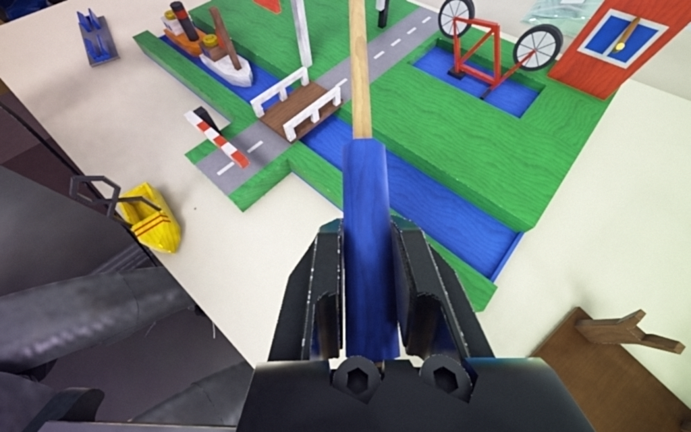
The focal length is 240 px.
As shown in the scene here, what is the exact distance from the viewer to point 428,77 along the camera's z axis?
31.9 centimetres

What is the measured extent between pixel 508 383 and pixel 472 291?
20.1 cm

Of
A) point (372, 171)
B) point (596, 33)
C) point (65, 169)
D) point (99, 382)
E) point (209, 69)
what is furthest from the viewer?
point (99, 382)

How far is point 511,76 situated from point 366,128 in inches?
13.80

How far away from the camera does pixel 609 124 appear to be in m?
0.31

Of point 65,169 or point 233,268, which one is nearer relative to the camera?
point 233,268

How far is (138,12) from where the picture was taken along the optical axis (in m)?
0.46

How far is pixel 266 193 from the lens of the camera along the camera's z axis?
275 millimetres

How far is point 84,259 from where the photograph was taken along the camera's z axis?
1060mm

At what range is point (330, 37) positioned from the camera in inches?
14.29

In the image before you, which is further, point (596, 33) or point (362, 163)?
point (596, 33)

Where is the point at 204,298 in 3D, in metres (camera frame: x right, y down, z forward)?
(-0.133, 0.077, 0.226)

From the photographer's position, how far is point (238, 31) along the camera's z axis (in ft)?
1.23

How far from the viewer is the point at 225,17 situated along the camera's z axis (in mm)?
392

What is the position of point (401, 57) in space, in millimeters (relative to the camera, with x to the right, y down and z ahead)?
(80, -223, 339)

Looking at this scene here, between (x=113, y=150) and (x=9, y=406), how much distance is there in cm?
28.9

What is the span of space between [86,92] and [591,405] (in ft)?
2.24
